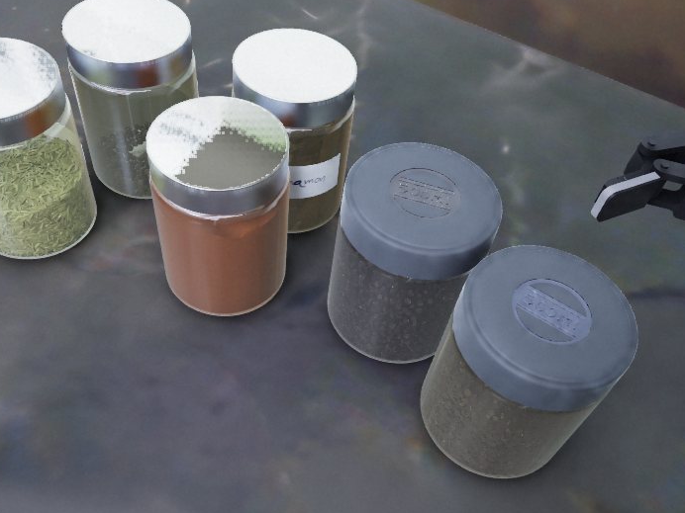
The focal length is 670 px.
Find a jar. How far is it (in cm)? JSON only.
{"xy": [510, 451], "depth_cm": 36.1}
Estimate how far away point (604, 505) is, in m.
0.39
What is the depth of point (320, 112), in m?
0.41
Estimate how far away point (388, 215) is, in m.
0.36
